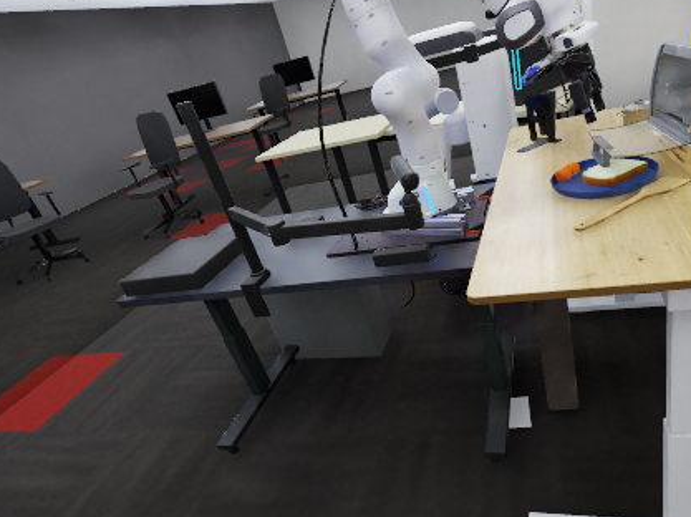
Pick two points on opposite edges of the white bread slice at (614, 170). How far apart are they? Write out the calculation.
Physical span ≈ 13.9 cm
Opposite edges: (587, 183), (638, 160)
Span in the image = √((638 − 587)² + (183 − 160)²) = 56 px
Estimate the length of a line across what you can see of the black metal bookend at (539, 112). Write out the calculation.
Physical span ≈ 16.5 cm
Opposite edges: (539, 94), (539, 145)
Span in the image = 145 − 94 = 51 px
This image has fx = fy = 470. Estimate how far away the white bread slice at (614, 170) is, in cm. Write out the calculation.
Depth = focal length × physical span / span in the image = 470 × 13.9 / 56 = 116.7 cm
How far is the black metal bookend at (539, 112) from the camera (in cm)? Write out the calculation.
Depth = focal length × physical span / span in the image = 470 × 16.5 / 51 = 152.1 cm
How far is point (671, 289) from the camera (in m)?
0.736
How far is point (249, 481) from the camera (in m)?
1.678
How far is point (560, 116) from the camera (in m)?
2.410
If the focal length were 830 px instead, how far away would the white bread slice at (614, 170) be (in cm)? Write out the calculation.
Depth = focal length × physical span / span in the image = 830 × 13.9 / 56 = 206.0 cm
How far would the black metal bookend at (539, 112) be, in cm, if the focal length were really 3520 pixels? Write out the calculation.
Depth = focal length × physical span / span in the image = 3520 × 16.5 / 51 = 1138.8 cm
